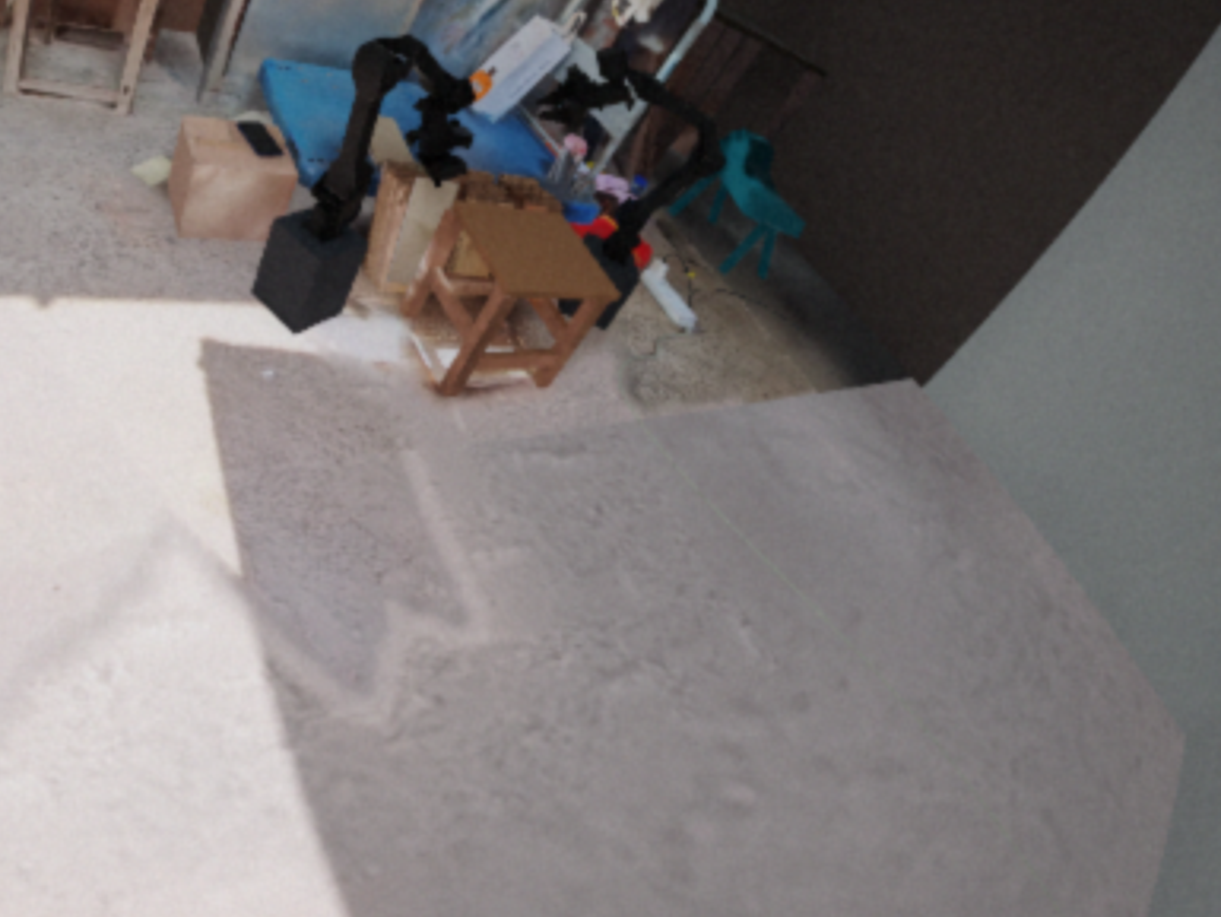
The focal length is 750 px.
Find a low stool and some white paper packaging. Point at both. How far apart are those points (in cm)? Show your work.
Low stool: at (515, 236), depth ≈ 145.6 cm
White paper packaging: at (528, 46), depth ≈ 204.4 cm
Difference across the image ≈ 67.2 cm
Depth difference = 204.4 − 145.6 = 58.8 cm
Distance = √(difference across the image² + depth difference²) = √(67.2² + 58.8²) = 89.3 cm
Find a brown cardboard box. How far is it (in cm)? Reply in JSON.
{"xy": [242, 179], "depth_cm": 138.3}
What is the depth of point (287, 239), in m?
1.30
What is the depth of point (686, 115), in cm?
165.8
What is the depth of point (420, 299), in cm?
157.1
